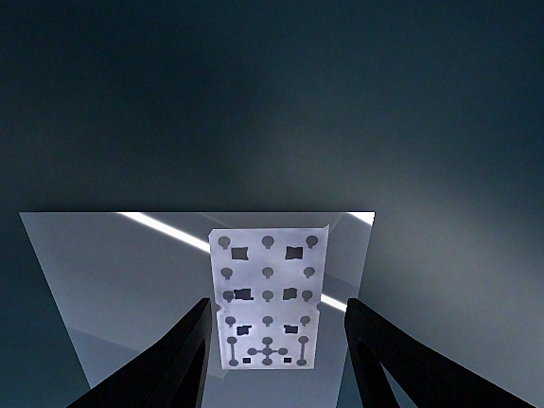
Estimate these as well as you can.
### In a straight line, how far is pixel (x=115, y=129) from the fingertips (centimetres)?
I estimate 8.8 centimetres.

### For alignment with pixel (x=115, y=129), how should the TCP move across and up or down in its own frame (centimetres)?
It's 5.4 centimetres to the left and 6.8 centimetres up.

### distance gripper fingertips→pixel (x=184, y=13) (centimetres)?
10.4 centimetres.

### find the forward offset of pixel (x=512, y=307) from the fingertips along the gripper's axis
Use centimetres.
About 1.0 centimetres, forward only.

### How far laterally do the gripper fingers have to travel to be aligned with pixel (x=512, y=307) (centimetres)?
Best guess: 10.5 centimetres to the right.

